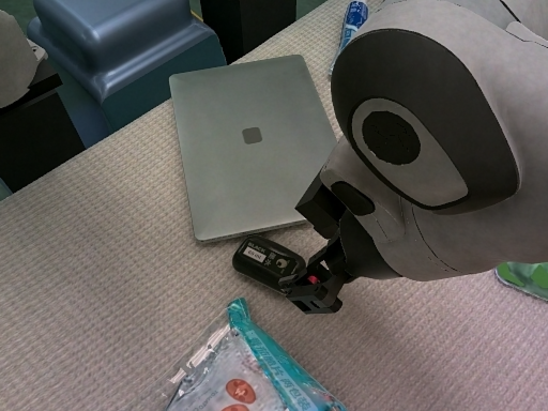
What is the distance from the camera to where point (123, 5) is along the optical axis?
0.833m

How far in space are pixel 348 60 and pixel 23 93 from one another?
643mm

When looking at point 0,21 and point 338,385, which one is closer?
point 338,385

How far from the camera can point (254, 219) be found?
605 mm

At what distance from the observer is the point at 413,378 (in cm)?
51.0

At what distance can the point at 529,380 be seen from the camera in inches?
19.97

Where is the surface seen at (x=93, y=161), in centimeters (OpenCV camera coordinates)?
(-25.0, -6.2, 68.1)

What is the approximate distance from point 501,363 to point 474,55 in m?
0.407

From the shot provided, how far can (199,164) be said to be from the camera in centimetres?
65.5

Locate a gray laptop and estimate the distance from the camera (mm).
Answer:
(230, 141), 677 mm

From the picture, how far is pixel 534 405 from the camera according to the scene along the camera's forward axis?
1.620 ft

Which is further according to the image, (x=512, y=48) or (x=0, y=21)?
(x=0, y=21)

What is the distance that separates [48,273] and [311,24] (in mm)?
577

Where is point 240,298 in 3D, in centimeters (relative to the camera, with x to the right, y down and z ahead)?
(-3.8, 10.4, 55.4)

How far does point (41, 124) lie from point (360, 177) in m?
0.636

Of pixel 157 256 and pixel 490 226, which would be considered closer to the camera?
pixel 490 226

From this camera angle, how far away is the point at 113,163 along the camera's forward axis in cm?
67.8

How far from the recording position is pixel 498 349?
1.725 ft
